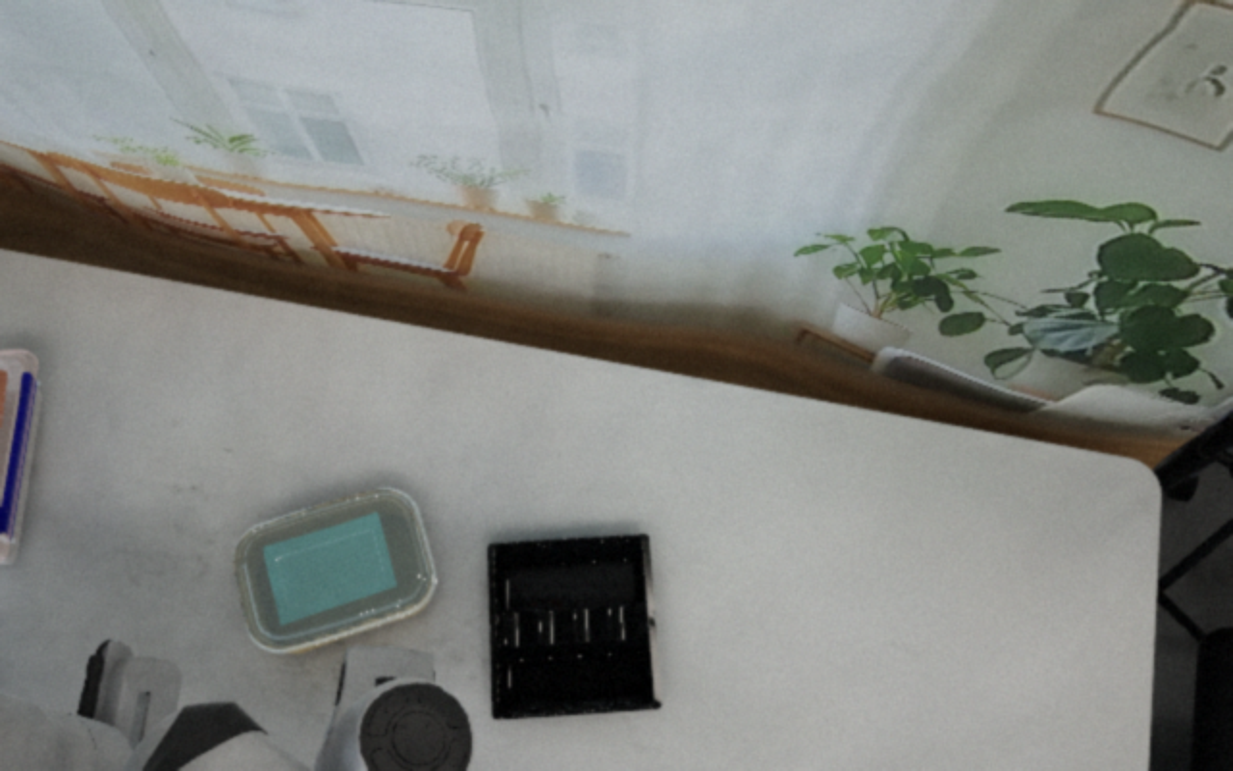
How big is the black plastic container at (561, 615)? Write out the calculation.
True size: about 15.7 cm
Opposite edges: (566, 538), (577, 715)
Size in pixels = sqrt((577 - 566)^2 + (715 - 538)^2) = 177 px
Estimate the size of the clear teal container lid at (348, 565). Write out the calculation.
True size: about 16.9 cm
Opposite edges: (240, 597), (429, 543)
Size in pixels = sqrt((429 - 240)^2 + (597 - 543)^2) = 197 px
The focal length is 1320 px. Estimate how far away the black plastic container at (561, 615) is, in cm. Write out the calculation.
Distance = focal length * true size / size in pixels = 1320 * 15.7 / 177 = 117.1 cm
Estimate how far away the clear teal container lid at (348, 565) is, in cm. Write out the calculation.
Distance = focal length * true size / size in pixels = 1320 * 16.9 / 197 = 113.2 cm
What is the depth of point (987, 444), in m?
1.26
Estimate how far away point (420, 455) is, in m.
1.26
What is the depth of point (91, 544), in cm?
122.7
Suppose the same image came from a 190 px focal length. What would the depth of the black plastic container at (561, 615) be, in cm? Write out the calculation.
Distance = focal length * true size / size in pixels = 190 * 15.7 / 177 = 16.9 cm
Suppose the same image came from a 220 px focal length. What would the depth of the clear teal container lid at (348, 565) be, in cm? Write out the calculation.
Distance = focal length * true size / size in pixels = 220 * 16.9 / 197 = 18.9 cm
